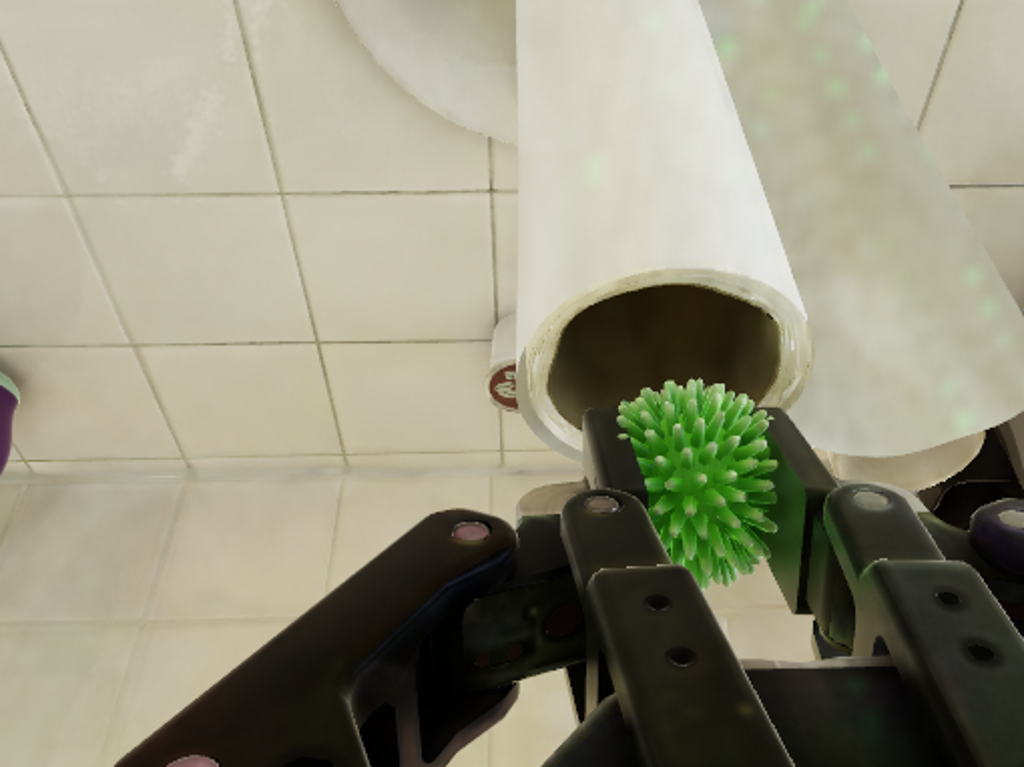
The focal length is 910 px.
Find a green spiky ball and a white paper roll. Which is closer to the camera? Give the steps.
Green spiky ball: pixel (701, 521), depth ≈ 14.7 cm
White paper roll: pixel (713, 77), depth ≈ 22.8 cm
Comparison: 14.7 < 22.8
Answer: green spiky ball
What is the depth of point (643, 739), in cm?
7.7
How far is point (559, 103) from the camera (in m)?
0.219
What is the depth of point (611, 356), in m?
0.217
